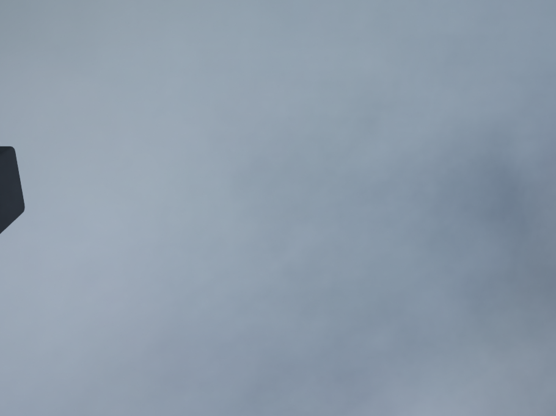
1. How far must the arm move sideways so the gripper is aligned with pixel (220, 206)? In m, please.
left: 0.037
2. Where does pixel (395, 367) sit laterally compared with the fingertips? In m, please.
right: 0.065
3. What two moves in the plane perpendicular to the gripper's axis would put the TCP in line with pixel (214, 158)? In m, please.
left: 0.038, then down: 0.056
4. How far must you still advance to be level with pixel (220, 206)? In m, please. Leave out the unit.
0.187
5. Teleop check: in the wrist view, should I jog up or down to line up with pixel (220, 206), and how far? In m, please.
down: 0.082
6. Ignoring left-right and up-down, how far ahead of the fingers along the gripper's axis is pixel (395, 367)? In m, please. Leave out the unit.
0.221
